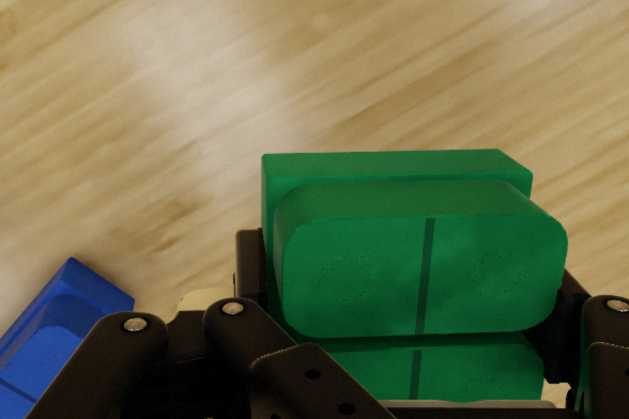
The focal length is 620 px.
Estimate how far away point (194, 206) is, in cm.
23.4
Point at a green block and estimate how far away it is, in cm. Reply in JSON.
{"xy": [444, 206], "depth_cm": 12.8}
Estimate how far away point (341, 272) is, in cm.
12.7
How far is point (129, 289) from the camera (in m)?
0.243
